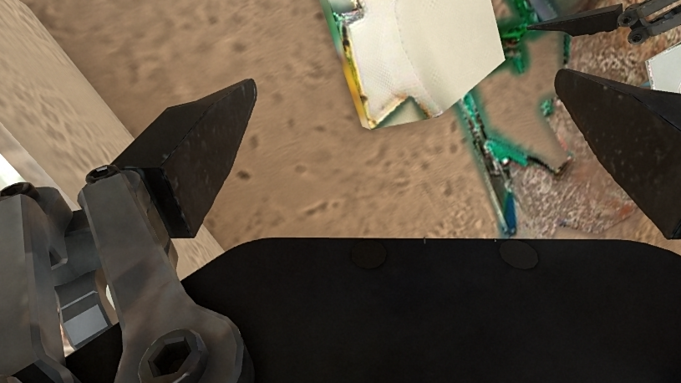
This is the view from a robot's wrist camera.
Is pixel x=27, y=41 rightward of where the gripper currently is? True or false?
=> false
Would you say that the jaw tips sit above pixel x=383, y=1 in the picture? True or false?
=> False.
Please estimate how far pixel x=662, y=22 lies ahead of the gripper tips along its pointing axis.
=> 99 millimetres in the pointing direction.
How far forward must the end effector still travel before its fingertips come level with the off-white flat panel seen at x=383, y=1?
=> 158 millimetres along the approach axis.
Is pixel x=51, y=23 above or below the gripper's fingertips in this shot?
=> Pixel x=51, y=23 appears above the gripper's fingertips in the shot.
